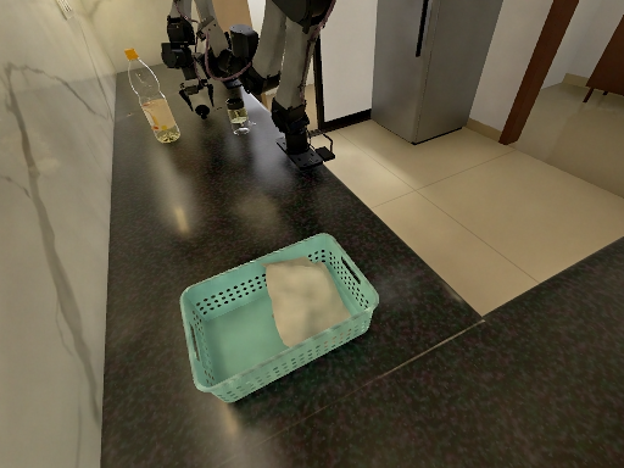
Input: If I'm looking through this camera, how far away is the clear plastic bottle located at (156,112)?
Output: approx. 94.8 centimetres
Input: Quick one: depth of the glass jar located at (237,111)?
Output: approx. 97.0 centimetres
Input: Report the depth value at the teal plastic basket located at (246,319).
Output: approx. 50.1 centimetres
